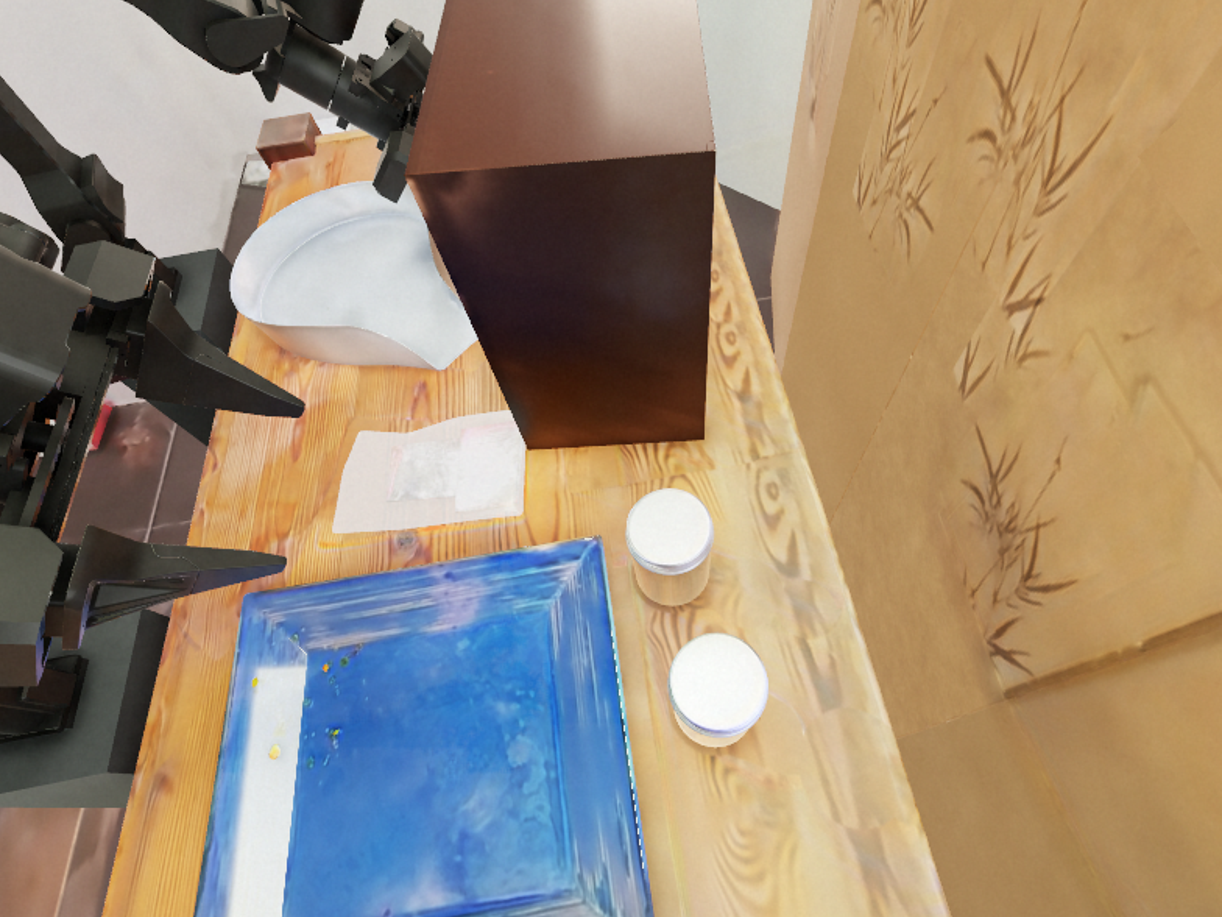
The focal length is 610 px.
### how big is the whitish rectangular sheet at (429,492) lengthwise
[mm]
184

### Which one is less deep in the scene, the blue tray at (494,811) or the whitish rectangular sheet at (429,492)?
blue tray

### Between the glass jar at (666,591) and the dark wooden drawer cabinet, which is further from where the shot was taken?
glass jar

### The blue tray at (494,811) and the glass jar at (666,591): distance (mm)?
205

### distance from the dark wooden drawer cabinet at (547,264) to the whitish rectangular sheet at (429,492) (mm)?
275

